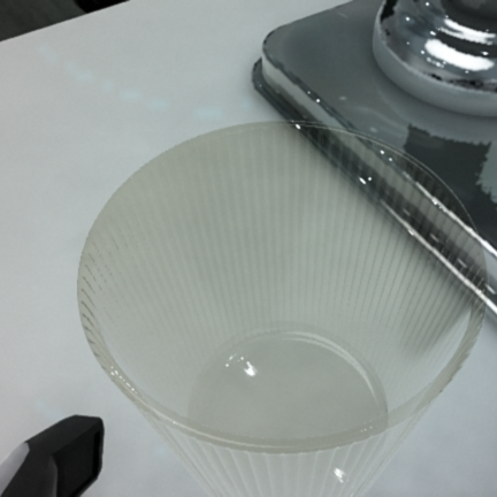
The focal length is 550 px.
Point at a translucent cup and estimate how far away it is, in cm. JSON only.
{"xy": [237, 319], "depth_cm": 20.0}
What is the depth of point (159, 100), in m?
0.314
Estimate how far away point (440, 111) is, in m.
0.278
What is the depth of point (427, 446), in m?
0.197
